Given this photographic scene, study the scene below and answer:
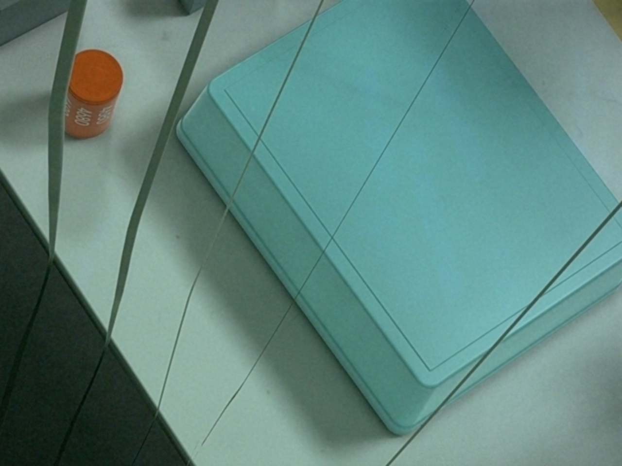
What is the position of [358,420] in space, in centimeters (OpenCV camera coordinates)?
(3.8, 15.0, 201.7)

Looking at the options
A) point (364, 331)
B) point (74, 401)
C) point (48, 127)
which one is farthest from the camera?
point (74, 401)

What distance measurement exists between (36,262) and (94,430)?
20.3 centimetres

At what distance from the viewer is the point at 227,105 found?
1.975 meters

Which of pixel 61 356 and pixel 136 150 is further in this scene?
pixel 61 356

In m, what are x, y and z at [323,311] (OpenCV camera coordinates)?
(0.010, 0.063, 2.007)

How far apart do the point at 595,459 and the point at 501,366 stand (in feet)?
0.353

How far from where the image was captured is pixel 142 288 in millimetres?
2020

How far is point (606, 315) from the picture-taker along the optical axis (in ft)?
6.848

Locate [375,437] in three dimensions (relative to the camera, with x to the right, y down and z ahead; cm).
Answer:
(5.2, 16.4, 201.5)

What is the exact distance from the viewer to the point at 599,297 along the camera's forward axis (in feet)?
6.801

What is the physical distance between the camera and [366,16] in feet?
6.636

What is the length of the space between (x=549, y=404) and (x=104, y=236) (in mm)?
388

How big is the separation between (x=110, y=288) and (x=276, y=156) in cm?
17.6

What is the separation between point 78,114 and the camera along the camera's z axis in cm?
200.7

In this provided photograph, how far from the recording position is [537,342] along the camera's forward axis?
2056 millimetres

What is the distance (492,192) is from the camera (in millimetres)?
1993

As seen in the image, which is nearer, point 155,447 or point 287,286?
point 287,286

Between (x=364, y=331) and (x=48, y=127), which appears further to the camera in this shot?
(x=364, y=331)

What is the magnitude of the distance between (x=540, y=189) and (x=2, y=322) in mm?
947

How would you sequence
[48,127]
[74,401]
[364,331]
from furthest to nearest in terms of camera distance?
1. [74,401]
2. [364,331]
3. [48,127]

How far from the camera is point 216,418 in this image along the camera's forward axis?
6.546ft

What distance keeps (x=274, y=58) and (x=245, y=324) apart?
0.709 feet
